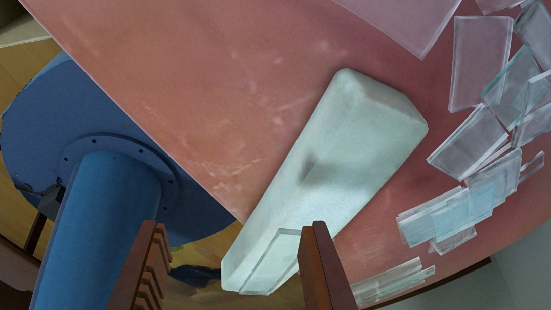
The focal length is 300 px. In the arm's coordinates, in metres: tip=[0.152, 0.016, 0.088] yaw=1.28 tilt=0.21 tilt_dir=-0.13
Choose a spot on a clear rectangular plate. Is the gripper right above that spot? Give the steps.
Clear rectangular plate: at (531, 29)
Where the gripper would land: (231, 107)
Error right in the picture ≈ 0.161 m
Error up in the picture ≈ 0.065 m
Picture right, in the arm's axes = (cos(yaw), sin(yaw)) = (cos(1.28), sin(1.28)) = (0.287, 0.958)
Picture up, in the arm's axes = (-sin(yaw), cos(yaw)) = (-0.958, 0.287)
Move = error right * picture right + error up * picture up = 0.161 * (0.287, 0.958) + 0.065 * (-0.958, 0.287) = (-0.016, 0.173) m
Target = tip + move = (0.152, 0.016) + (-0.016, 0.173) = (0.136, 0.189) m
Length of the move = sqrt((-0.016)^2 + 0.173^2) = 0.174 m
Lined up (within 0.02 m)? 0.174 >= 0.02, so no
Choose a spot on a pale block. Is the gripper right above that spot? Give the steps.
Pale block: at (351, 126)
Where the gripper would land: (231, 107)
Error right in the picture ≈ 0.048 m
Error up in the picture ≈ 0.009 m, ignoring height (the point only appears below the landing spot because of the viewpoint)
Picture right, in the arm's axes = (cos(yaw), sin(yaw)) = (cos(1.28), sin(1.28)) = (0.287, 0.958)
Picture up, in the arm's axes = (-sin(yaw), cos(yaw)) = (-0.958, 0.287)
Move = error right * picture right + error up * picture up = 0.048 * (0.287, 0.958) + 0.009 * (-0.958, 0.287) = (0.005, 0.049) m
Target = tip + move = (0.152, 0.016) + (0.005, 0.049) = (0.157, 0.065) m
Length of the move = sqrt(0.005^2 + 0.049^2) = 0.049 m
Lined up (within 0.02 m)? 0.049 >= 0.02, so no
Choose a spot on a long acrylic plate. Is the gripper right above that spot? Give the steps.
Long acrylic plate: at (428, 272)
Where the gripper would land: (231, 107)
Error right in the picture ≈ 0.232 m
Error up in the picture ≈ -0.223 m
Picture right, in the arm's axes = (cos(yaw), sin(yaw)) = (cos(1.28), sin(1.28)) = (0.287, 0.958)
Picture up, in the arm's axes = (-sin(yaw), cos(yaw)) = (-0.958, 0.287)
Move = error right * picture right + error up * picture up = 0.232 * (0.287, 0.958) + (-0.223) * (-0.958, 0.287) = (0.280, 0.158) m
Target = tip + move = (0.152, 0.016) + (0.280, 0.158) = (0.432, 0.174) m
Length of the move = sqrt(0.280^2 + 0.158^2) = 0.322 m
Lined up (within 0.02 m)? 0.322 >= 0.02, so no
